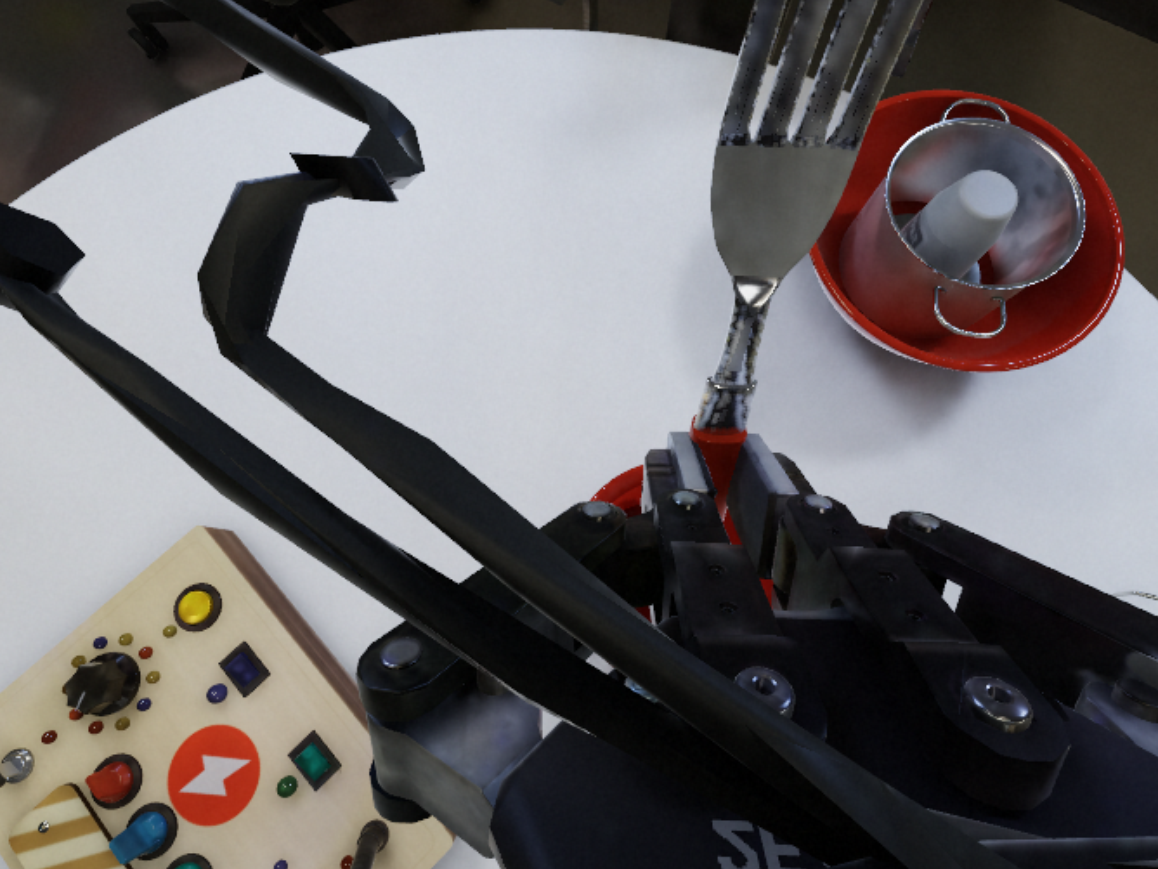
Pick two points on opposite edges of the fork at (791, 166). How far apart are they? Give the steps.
Real span: about 2.6 cm
Edge pixels: (717, 138), (845, 186)
Span in the image = sqrt((845 - 717)^2 + (186 - 138)^2) = 137 px
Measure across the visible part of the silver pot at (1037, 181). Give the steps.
Real span: about 8.5 cm
Edge pixels: (890, 165), (1019, 291)
Span in the image = sqrt((1019 - 890)^2 + (291 - 165)^2) = 180 px
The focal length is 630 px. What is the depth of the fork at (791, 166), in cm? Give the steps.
Depth = focal length * real span / span in the image = 630 * 2.6 / 137 = 12.0 cm
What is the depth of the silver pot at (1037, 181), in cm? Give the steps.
Depth = focal length * real span / span in the image = 630 * 8.5 / 180 = 29.8 cm
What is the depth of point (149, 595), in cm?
30.4
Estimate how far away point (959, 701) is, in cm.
7.0
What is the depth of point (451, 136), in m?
0.40
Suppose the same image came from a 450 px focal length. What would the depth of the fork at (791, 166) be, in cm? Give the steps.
Depth = focal length * real span / span in the image = 450 * 2.6 / 137 = 8.5 cm
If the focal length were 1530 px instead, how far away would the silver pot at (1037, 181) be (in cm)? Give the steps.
Depth = focal length * real span / span in the image = 1530 * 8.5 / 180 = 72.2 cm
